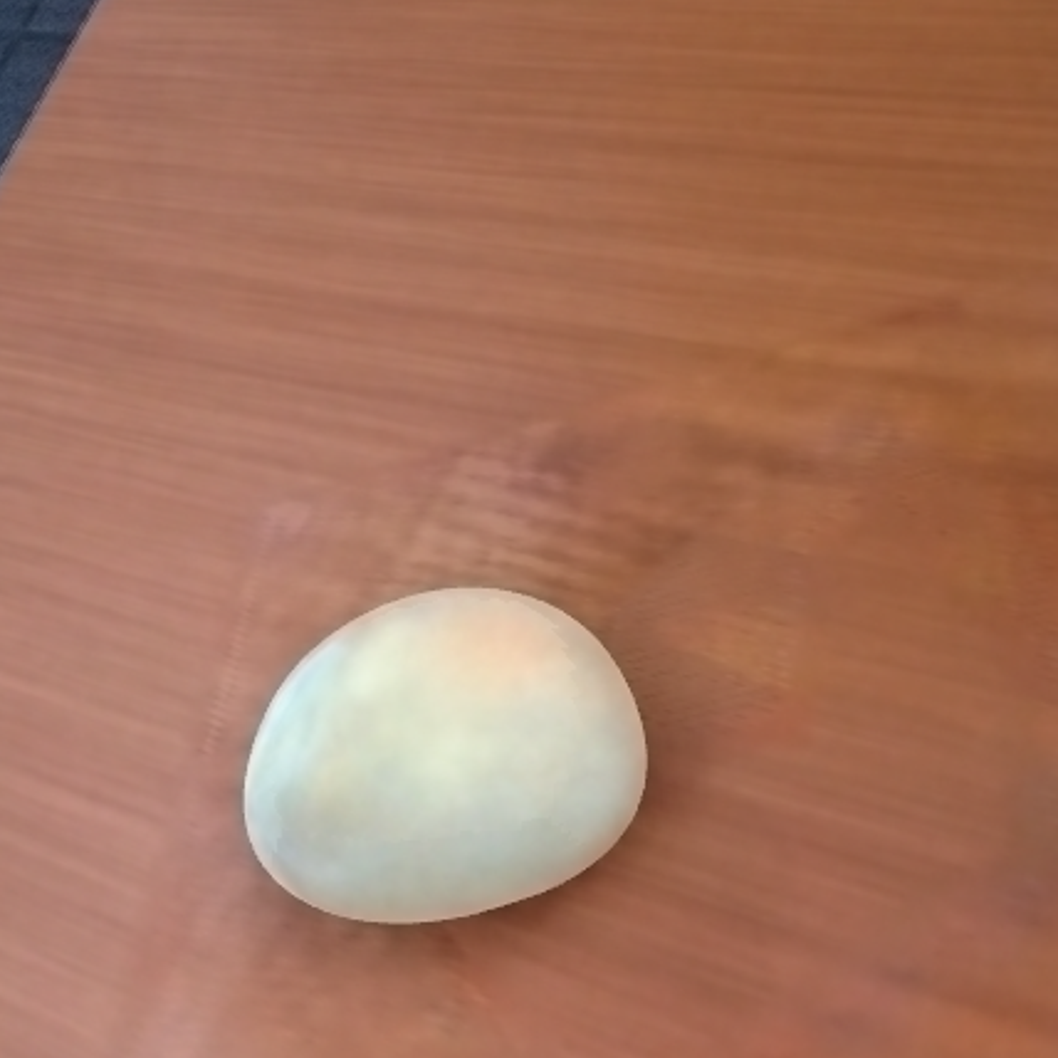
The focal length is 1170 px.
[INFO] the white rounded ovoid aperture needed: 5.1 cm
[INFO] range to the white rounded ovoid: 13.4 cm
